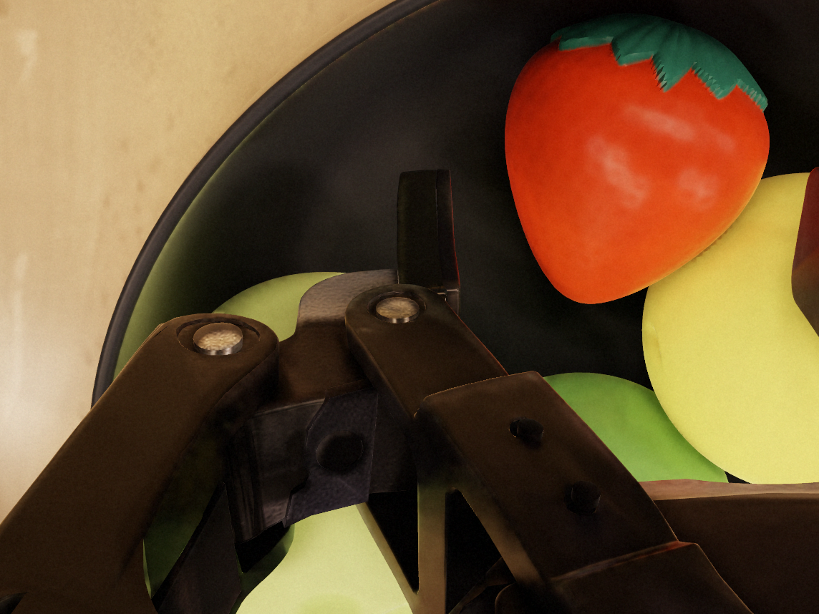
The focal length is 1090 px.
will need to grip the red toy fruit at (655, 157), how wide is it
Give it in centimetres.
Just about 4.5 centimetres.

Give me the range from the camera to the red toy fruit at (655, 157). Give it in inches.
Looks like 6.7 inches.

